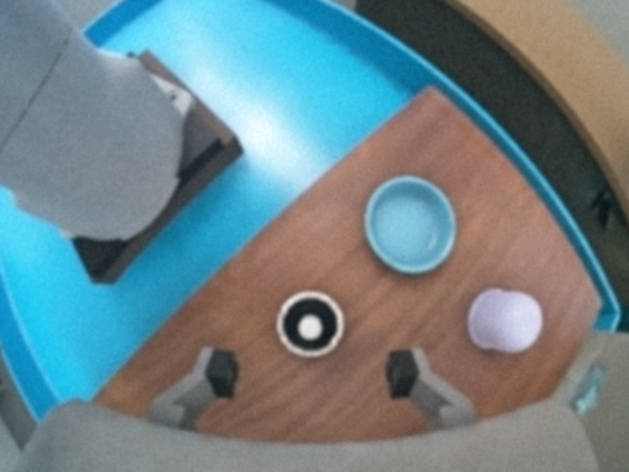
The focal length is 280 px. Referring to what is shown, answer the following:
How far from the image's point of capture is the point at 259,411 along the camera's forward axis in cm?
19.3

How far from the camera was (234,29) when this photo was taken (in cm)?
30.4

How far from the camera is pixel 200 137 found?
8.32 inches

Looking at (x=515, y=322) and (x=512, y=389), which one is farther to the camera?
(x=512, y=389)

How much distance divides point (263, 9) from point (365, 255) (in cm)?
37.5

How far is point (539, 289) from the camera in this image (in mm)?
209

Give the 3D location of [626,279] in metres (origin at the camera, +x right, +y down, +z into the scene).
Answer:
(0.877, 0.126, 0.426)

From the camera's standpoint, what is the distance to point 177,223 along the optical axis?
25.8 cm

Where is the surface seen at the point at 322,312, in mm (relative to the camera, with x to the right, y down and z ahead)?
(5, 53, 188)

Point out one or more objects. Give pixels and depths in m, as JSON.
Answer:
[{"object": "pale lavender cup", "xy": [495, 317], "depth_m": 0.169}, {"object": "light blue round bowl", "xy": [408, 226], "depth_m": 0.215}]

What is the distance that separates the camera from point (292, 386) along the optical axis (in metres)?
0.197

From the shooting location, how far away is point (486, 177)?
0.226 meters

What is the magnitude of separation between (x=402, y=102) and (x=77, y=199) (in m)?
0.320

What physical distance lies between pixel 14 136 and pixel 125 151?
81mm

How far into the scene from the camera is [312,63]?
29.1cm

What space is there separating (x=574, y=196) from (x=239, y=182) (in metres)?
0.792

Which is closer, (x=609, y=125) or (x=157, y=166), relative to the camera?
(x=157, y=166)

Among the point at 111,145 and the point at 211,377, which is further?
the point at 111,145
